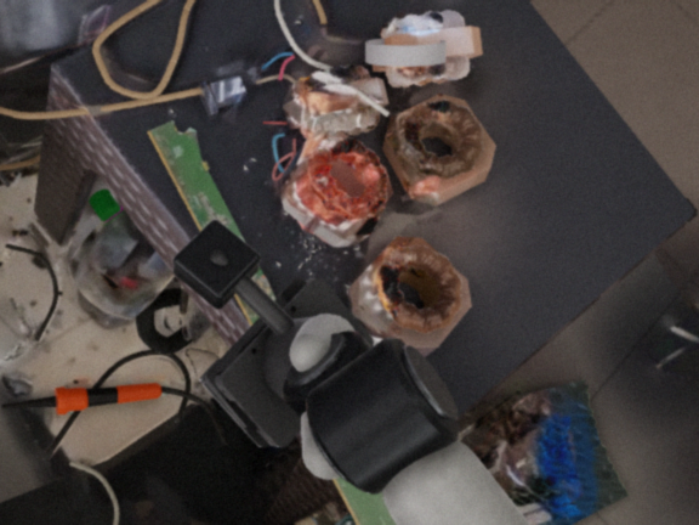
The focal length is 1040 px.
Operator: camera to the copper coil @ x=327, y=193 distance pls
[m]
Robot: 0.911 m.
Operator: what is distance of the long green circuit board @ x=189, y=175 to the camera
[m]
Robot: 0.952 m.
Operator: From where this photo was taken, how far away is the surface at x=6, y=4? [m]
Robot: 0.955 m.
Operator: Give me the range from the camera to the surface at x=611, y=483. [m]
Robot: 1.403 m.
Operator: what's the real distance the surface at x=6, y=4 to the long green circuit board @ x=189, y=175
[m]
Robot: 0.233 m.
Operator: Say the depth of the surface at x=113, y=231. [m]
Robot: 1.236 m.
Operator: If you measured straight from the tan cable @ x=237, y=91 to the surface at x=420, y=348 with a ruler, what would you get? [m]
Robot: 0.293 m.
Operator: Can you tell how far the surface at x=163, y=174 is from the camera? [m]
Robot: 0.948 m.
